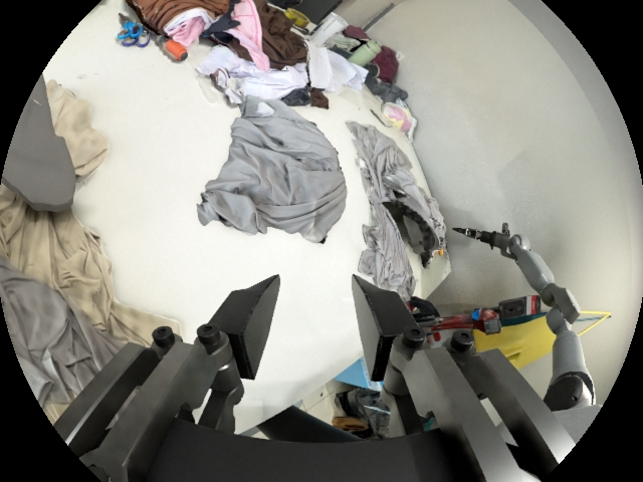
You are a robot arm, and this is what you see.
What is the distance between the camera and the white paper sheets at pixel (322, 63)? Use cm. Leave out the unit.
57.5
Give me the depth of the white cylinder at pixel (317, 37). Use cm. Leave out the unit.
65.0
is the camera less than 20 cm away from the pale lilac garment at pixel (283, 83)
True or false?
false
